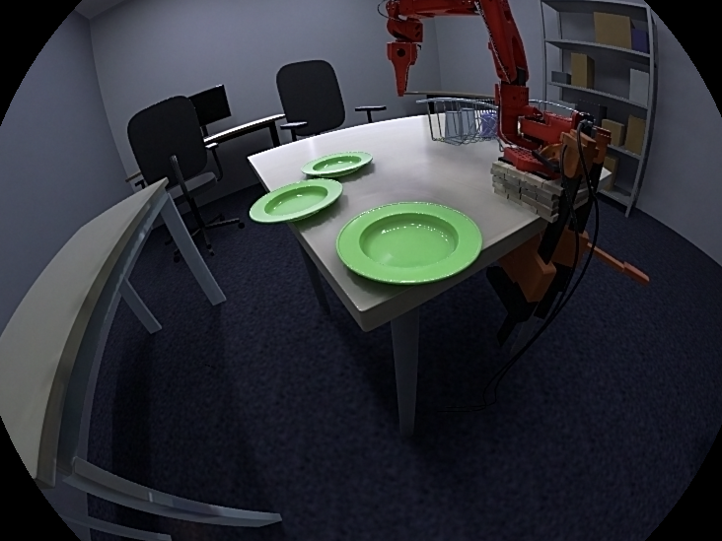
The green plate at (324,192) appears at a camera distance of 35.5 centimetres.
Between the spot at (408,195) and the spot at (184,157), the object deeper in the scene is the spot at (184,157).
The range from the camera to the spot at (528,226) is 24.8 centimetres.
